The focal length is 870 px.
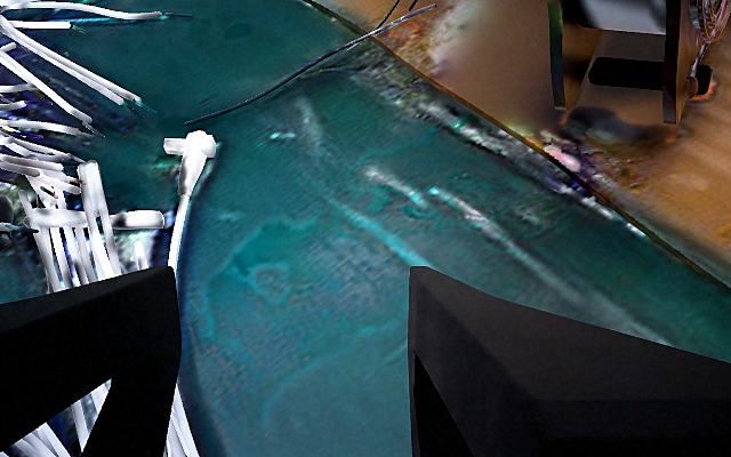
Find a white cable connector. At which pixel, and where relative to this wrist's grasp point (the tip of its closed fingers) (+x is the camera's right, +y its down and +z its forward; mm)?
[191, 171], offset (-56, -33, 204)

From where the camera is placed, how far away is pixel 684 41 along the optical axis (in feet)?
0.85

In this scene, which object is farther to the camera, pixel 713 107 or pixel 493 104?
pixel 493 104

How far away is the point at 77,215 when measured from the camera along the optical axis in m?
0.33

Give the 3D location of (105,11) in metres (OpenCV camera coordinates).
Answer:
(-0.127, -0.106, 0.425)

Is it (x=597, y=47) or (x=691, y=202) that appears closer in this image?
(x=691, y=202)

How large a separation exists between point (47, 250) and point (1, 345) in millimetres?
272

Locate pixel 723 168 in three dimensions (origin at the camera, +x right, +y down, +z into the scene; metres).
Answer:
(0.111, -0.019, 0.269)

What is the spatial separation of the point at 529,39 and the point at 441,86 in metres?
0.04

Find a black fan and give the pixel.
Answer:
(681,46)

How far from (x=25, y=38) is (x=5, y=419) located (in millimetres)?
382

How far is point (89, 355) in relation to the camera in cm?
8.9

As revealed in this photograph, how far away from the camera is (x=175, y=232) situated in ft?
1.03

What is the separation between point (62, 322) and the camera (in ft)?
0.27

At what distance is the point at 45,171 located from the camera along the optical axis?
0.36 metres

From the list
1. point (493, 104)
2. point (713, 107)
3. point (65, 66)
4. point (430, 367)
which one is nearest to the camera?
point (430, 367)

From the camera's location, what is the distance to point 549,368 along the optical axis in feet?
0.19

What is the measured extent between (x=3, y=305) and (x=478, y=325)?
46mm

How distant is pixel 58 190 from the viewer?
1.124ft
